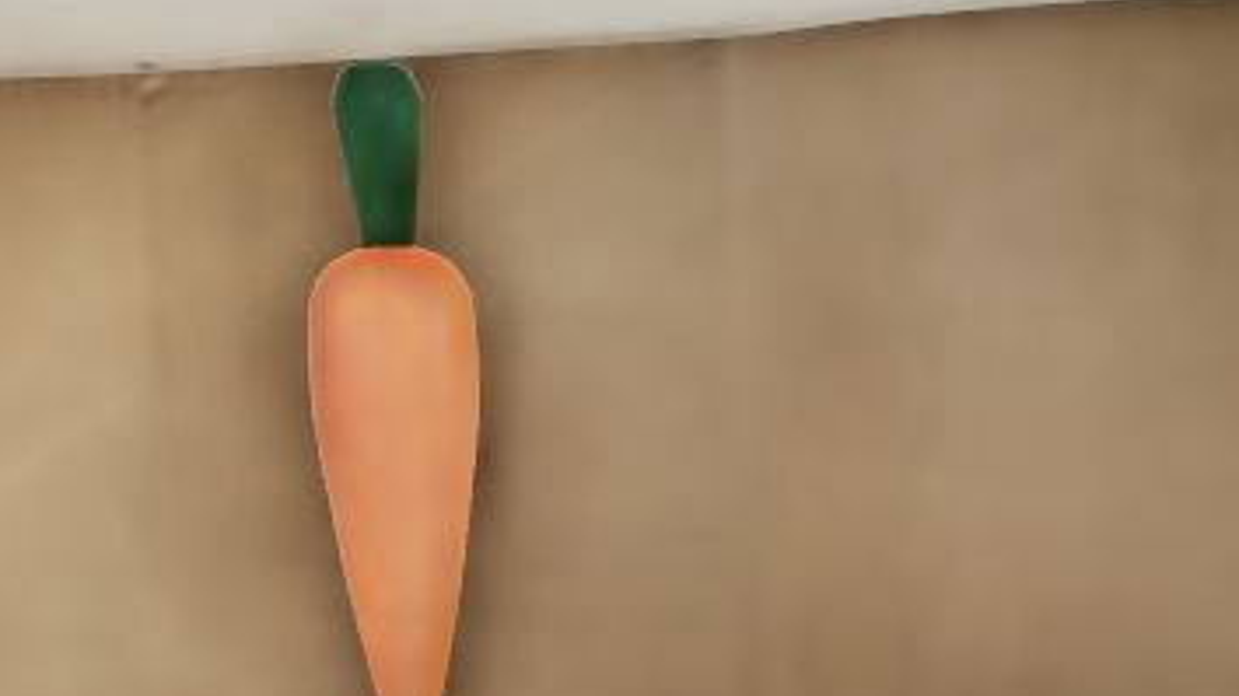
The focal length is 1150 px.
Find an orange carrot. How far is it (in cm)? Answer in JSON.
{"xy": [421, 361], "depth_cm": 19.2}
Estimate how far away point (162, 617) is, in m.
0.222
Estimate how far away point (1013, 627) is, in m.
0.216
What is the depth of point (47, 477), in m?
0.221
